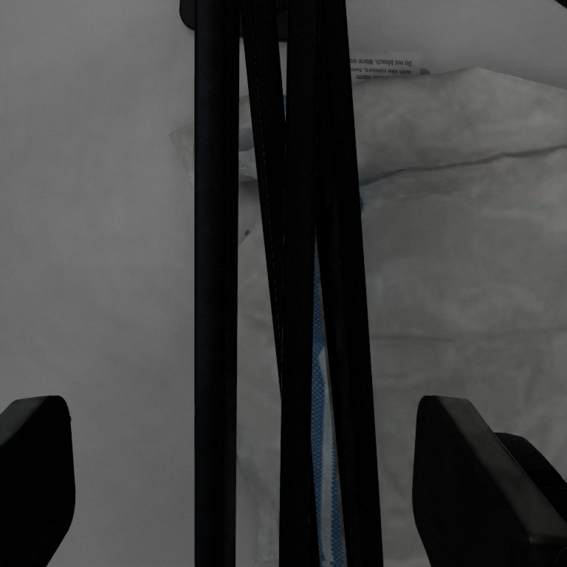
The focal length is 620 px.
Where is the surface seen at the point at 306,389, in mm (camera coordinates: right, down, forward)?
(3, 15, 88)

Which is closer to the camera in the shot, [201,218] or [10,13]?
[201,218]

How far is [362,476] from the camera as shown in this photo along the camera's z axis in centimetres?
11.7

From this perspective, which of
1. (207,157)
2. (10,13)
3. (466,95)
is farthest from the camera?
(10,13)

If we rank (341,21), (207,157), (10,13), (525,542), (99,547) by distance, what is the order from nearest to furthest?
1. (525,542)
2. (207,157)
3. (341,21)
4. (10,13)
5. (99,547)

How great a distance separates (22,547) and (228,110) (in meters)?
0.063

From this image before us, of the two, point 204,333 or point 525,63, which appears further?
point 525,63

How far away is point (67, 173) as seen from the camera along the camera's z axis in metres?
0.325

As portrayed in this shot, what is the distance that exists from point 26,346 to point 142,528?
120 millimetres

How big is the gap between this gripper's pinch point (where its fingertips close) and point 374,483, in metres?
0.032

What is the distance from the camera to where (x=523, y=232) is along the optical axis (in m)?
0.275

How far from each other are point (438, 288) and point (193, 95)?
0.159 metres

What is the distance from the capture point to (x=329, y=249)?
0.136m

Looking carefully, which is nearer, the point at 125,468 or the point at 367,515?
the point at 367,515

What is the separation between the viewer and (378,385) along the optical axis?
0.303 m

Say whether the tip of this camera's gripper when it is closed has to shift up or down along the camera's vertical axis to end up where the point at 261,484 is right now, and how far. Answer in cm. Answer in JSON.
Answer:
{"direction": "down", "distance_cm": 8.5}

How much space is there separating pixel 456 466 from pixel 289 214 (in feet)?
0.128

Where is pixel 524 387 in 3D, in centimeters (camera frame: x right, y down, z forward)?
(12.0, 5.2, 30.7)

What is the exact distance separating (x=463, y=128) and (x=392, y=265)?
0.071 m

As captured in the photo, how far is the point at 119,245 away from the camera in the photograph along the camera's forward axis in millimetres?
329

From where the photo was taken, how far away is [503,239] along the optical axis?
0.275m

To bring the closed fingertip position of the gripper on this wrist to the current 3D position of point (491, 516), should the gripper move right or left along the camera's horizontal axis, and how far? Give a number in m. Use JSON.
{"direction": "right", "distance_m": 0.028}

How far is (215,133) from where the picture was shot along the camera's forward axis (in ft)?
0.274

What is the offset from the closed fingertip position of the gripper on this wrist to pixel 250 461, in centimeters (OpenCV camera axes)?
(-1.2, 7.1, 23.9)

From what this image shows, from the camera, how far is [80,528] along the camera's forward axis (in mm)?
347

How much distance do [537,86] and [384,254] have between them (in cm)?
10.1

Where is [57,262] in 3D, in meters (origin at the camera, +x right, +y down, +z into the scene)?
(-0.121, -0.011, 0.330)
